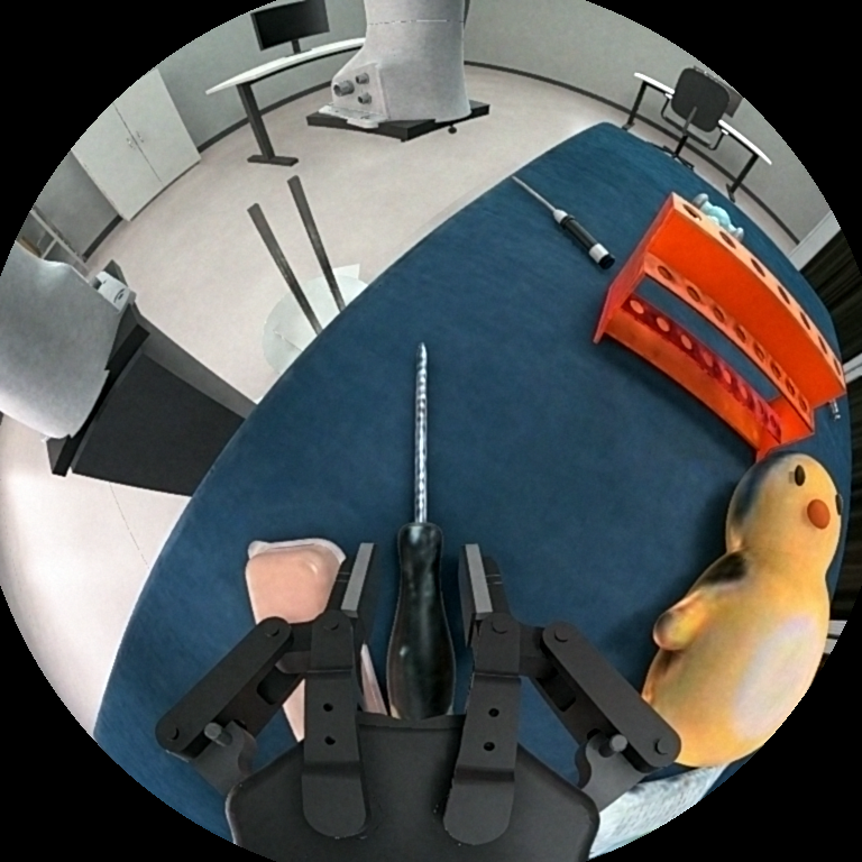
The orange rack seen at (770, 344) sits 9 inches from the gripper's fingertips.
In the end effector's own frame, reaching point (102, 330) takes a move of 11 inches left, 5 inches up and 3 inches forward.
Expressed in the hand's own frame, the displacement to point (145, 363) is 9 inches left, 3 inches up and 4 inches forward.
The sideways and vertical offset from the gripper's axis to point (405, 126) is 1 inch left and 13 inches up.
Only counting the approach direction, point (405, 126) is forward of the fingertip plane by 10 inches.
